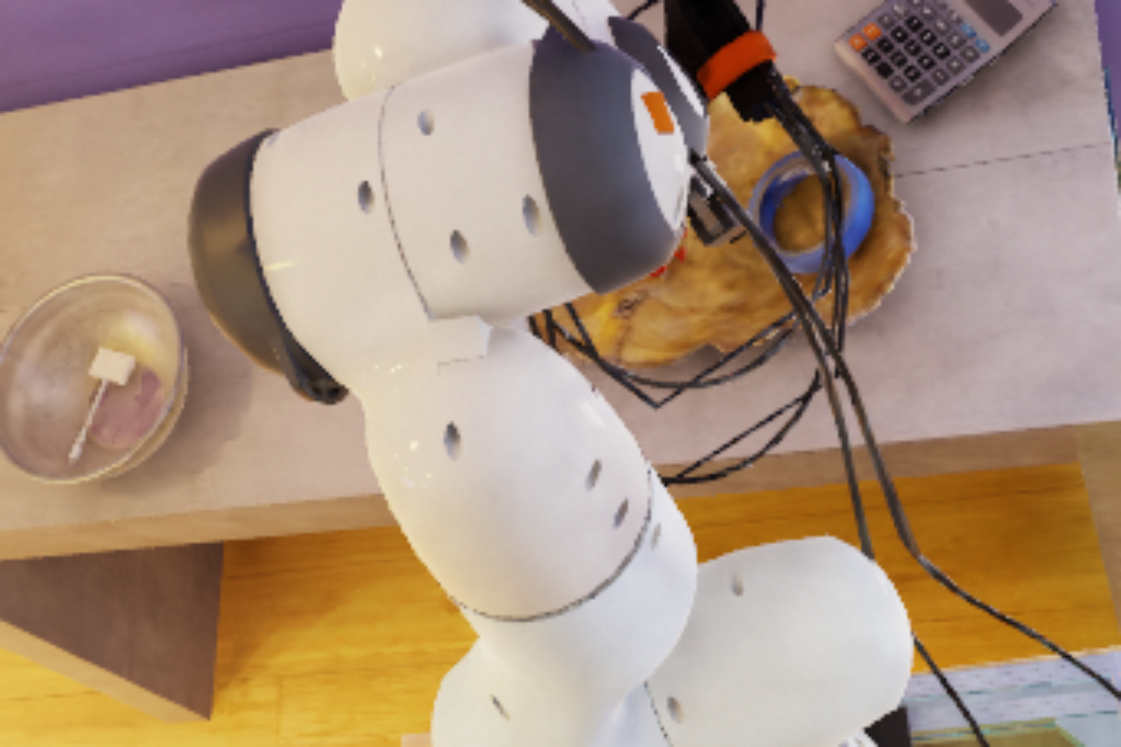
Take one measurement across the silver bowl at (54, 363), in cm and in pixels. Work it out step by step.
Real size: about 18.0 cm
Opposite edges: (85, 276), (85, 479)
Size in pixels = 479 - 276 = 203 px
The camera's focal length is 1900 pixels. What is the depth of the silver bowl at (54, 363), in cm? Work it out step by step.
Distance from the camera = focal length * real size / size in pixels = 1900 * 18.0 / 203 = 168.5 cm
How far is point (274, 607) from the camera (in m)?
2.442
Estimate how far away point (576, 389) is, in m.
0.796
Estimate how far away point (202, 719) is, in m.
2.408
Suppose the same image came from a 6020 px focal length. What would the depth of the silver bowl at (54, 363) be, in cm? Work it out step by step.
Distance from the camera = focal length * real size / size in pixels = 6020 * 18.0 / 203 = 533.8 cm
